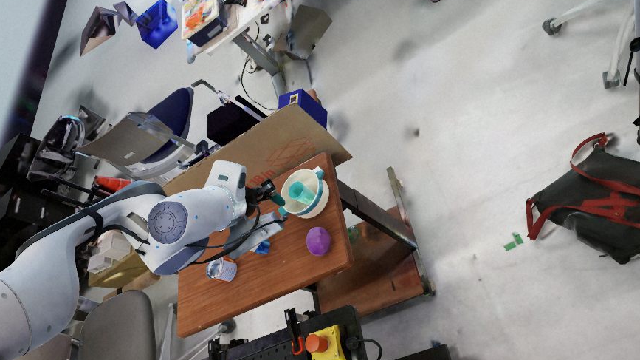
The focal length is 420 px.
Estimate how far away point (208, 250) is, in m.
1.27
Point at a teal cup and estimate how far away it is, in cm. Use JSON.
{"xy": [296, 187], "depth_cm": 111.3}
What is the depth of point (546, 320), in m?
1.40
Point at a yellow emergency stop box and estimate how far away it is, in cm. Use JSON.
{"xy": [327, 353], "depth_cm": 92.3}
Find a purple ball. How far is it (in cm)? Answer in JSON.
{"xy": [317, 241], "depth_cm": 100.4}
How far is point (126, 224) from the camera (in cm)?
73.0
